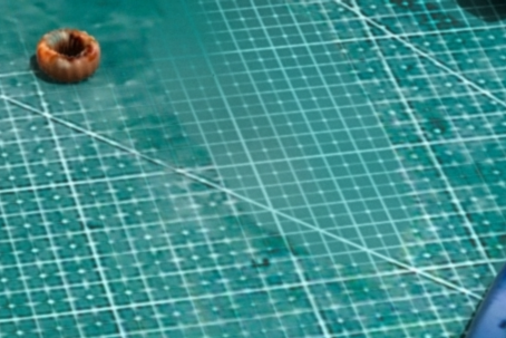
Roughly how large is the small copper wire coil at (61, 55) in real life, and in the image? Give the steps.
Actual size ≈ 1.8 cm
Opposite edges: (36, 55), (100, 55)
Apparent size = 100 - 36 = 64 px
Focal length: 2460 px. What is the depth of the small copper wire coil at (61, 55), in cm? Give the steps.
Depth = focal length · actual size / apparent size = 2460 · 1.8 / 64 = 69.2 cm
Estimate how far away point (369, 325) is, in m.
0.613
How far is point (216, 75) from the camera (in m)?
0.684
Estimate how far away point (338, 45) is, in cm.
69.9
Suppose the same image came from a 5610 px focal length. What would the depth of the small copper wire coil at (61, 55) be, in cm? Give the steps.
Depth = focal length · actual size / apparent size = 5610 · 1.8 / 64 = 157.8 cm
